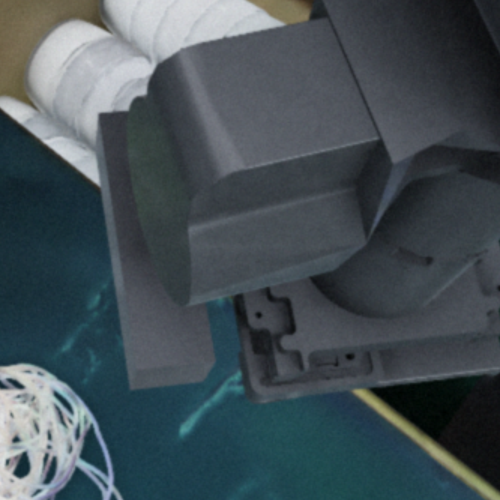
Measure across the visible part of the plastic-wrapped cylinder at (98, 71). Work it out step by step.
True size: about 11.2 cm
Endpoints: (56, 119), (126, 40)
Size in pixels = sqrt((126 - 56)^2 + (119 - 40)^2) = 106 px
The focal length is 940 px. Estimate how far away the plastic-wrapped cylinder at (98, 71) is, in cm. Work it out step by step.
Depth = focal length * true size / size in pixels = 940 * 11.2 / 106 = 99.3 cm
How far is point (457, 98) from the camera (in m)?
0.217
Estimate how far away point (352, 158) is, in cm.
21.9
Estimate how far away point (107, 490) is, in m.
0.562
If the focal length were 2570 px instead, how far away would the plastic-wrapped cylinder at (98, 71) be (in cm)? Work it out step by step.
Depth = focal length * true size / size in pixels = 2570 * 11.2 / 106 = 271.5 cm
